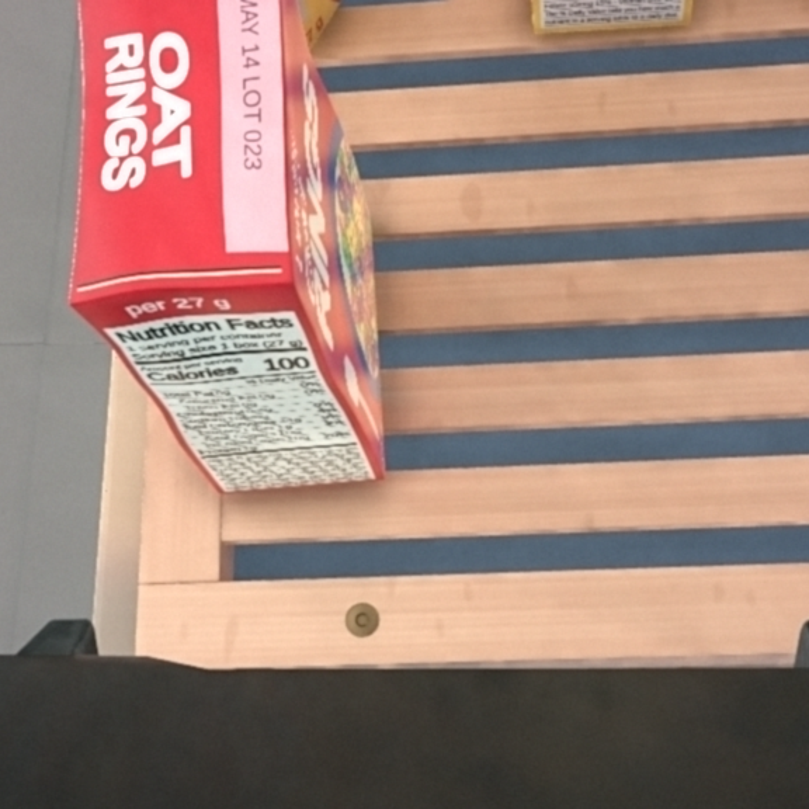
How far across, left or right, is the wooden slatted shelf at <334, 629> from the jaws (centimeters)? Tell me briefly.
Looks like 2.2 cm left.

Relative to the hand, does the point at <148, 86> fall on the left or right? Tell me briefly.
Left!

How far are the fingers' ends from the point at <452, 135> (centimeters)? Tell me briefly.
26.2 cm.

Is the fingertip distance to the red cereal box at <215, 131> shorter than 6.3 cm?
no

